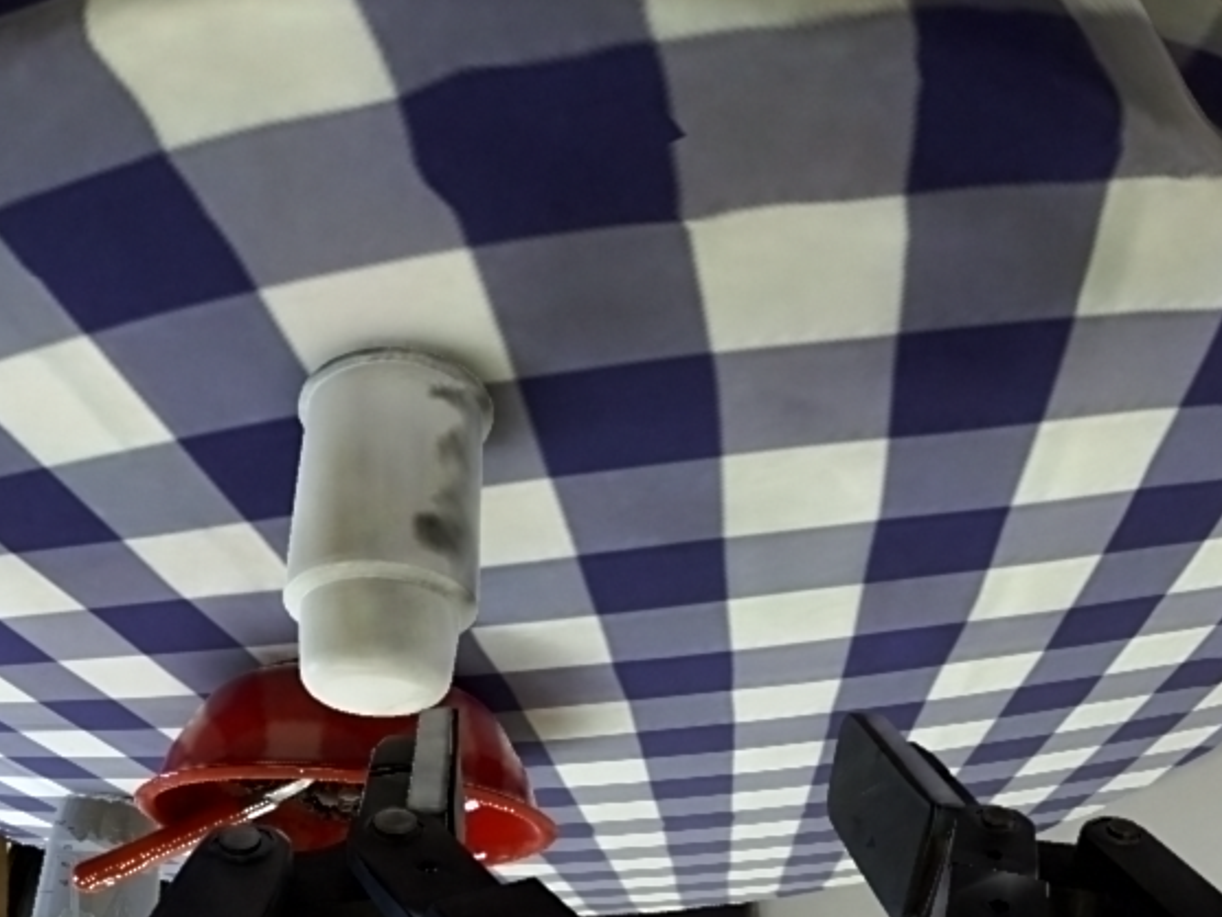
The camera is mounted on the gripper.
Before I do anything, I need to know how wide the white cup-shaped container is.
3.8 centimeters
What distance is the red-handled spoon from the camera at?
36.9 centimeters
For this image, determine the depth of the white cup-shaped container.
19.0 centimeters
How big is the white cup-shaped container along its longest side?
7.7 centimeters
